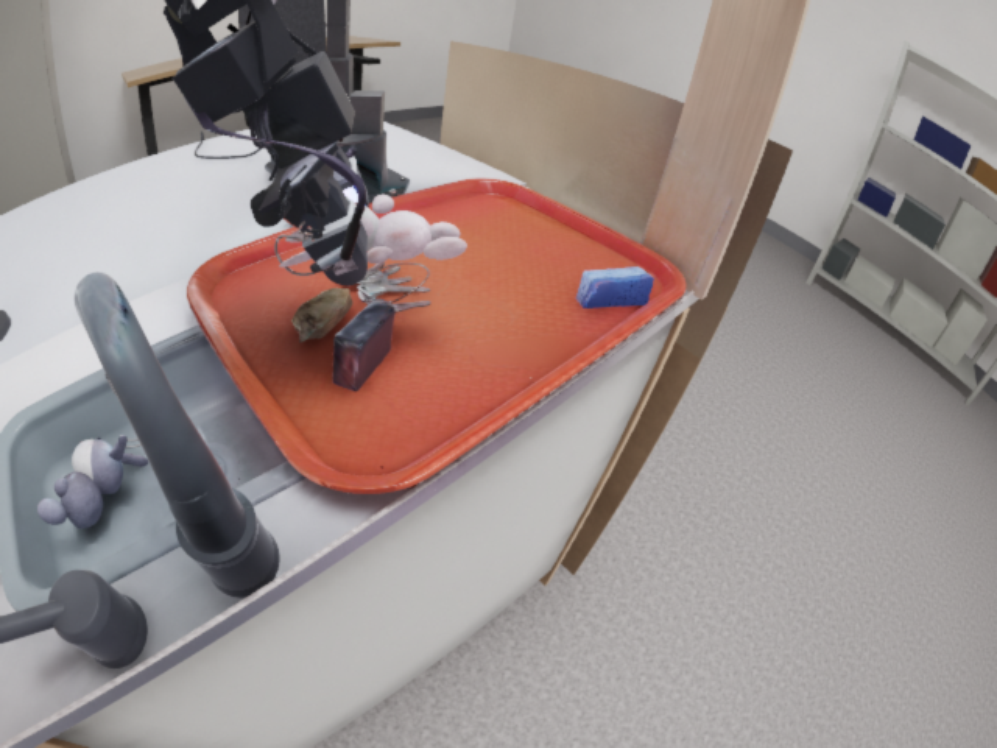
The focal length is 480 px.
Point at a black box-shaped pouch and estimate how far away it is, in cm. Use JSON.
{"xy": [357, 357], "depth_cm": 28.5}
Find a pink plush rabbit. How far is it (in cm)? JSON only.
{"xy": [404, 240], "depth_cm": 27.4}
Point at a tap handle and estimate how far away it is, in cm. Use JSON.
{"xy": [91, 628], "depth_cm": 13.4}
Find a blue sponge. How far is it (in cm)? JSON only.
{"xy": [592, 292], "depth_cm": 39.6}
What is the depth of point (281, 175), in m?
0.218
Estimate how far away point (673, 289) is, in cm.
43.5
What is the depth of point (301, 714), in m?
0.444
